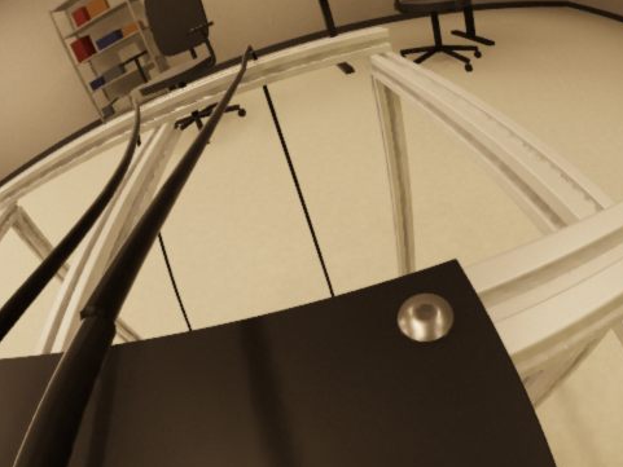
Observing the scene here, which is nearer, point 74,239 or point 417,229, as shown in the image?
point 74,239

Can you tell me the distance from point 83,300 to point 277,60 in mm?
219

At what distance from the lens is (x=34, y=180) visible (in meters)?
0.27

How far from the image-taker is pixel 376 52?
0.801 feet

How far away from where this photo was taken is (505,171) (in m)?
0.12

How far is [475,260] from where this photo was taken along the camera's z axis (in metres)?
0.84

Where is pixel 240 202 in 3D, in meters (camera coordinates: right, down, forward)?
(-0.295, -0.129, 1.351)

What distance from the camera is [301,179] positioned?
1360 mm

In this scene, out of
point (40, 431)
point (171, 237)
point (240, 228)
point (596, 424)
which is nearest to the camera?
point (40, 431)

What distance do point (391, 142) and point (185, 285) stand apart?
0.95 metres

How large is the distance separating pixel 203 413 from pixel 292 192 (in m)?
1.28

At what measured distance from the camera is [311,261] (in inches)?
39.58

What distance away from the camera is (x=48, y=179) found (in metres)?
0.26

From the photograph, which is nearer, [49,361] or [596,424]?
[49,361]

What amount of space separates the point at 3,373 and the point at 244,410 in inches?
3.06

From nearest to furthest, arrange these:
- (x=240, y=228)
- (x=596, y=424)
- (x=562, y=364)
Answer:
1. (x=562, y=364)
2. (x=596, y=424)
3. (x=240, y=228)

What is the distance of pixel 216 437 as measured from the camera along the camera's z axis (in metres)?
0.04

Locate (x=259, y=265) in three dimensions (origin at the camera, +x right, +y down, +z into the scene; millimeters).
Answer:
(-165, 104, 1049)

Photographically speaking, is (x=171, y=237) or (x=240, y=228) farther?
(x=171, y=237)

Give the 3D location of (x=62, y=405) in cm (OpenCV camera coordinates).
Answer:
(-2.0, 1.4, 1.9)

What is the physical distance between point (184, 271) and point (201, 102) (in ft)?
3.19

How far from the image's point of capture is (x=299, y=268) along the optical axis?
3.273 feet

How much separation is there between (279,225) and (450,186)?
621mm
